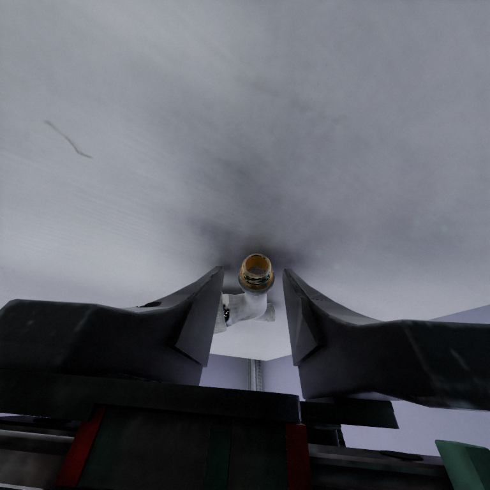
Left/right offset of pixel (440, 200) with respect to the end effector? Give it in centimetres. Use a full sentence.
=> The left-right offset of pixel (440, 200) with respect to the end effector is 10.4 cm right.
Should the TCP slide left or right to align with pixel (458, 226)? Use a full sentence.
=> To grasp pixel (458, 226), the jaws have to slide right.
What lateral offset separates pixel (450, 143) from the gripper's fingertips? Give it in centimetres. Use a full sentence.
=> The off-center distance of pixel (450, 143) from the gripper centerline is 8.5 cm right.
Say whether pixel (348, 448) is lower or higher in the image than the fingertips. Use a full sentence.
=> In the image, pixel (348, 448) appears lower than the fingertips.
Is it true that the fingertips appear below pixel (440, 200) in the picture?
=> Yes.
